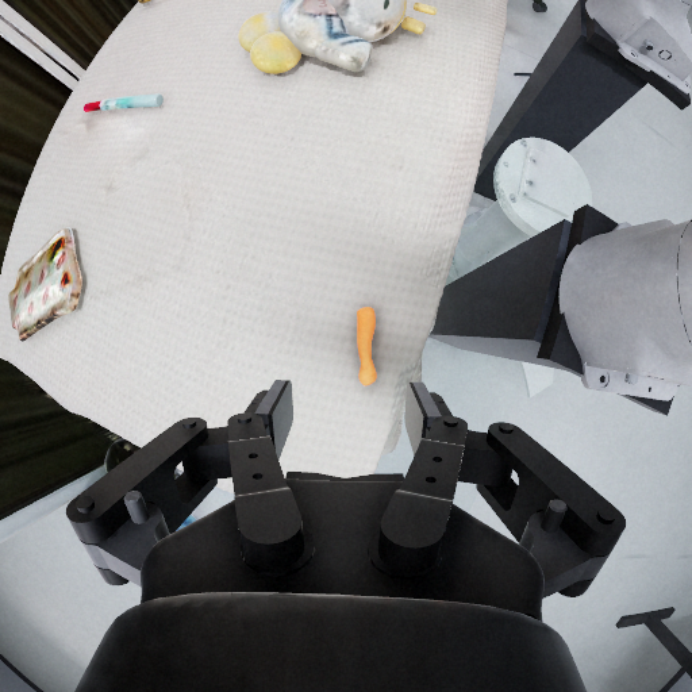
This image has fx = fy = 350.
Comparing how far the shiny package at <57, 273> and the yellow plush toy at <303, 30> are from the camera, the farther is the shiny package.
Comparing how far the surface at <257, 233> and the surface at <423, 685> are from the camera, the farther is the surface at <257, 233>.
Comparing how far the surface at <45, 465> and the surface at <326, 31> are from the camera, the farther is the surface at <45, 465>.
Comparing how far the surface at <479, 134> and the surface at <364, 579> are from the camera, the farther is the surface at <479, 134>.
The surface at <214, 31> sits 0.314 m from the camera.
